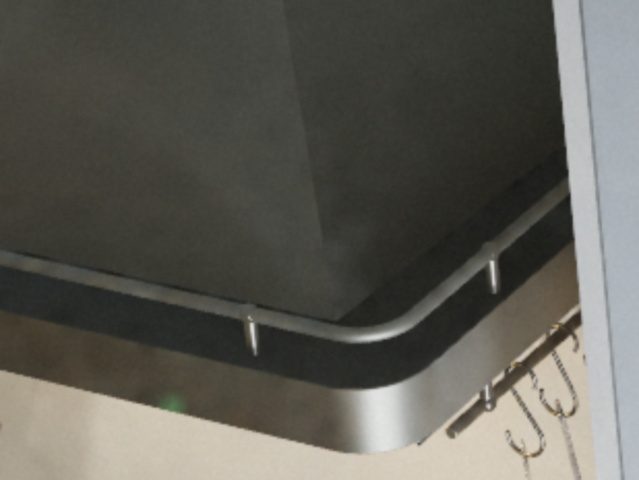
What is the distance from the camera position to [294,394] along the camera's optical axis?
2583mm

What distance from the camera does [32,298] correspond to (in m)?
2.721

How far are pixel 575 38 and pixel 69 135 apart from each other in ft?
1.411

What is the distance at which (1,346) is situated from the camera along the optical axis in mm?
2726

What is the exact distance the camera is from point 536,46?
2.849 meters

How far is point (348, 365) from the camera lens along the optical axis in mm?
2586

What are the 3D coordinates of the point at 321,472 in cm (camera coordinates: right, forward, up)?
(0.2, 330.7, -19.7)

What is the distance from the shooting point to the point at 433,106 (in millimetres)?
2759

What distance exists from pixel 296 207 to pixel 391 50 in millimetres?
153

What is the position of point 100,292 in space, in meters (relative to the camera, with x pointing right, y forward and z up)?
(-0.152, 2.718, -0.037)

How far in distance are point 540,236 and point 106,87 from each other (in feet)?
1.063

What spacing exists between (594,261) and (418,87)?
23.2 centimetres

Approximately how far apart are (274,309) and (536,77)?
12.02 inches

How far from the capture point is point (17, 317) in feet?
8.869

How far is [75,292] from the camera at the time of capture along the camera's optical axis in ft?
8.930

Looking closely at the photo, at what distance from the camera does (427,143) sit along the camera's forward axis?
108.07 inches

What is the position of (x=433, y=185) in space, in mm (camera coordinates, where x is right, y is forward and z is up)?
(80, 2739, 38)
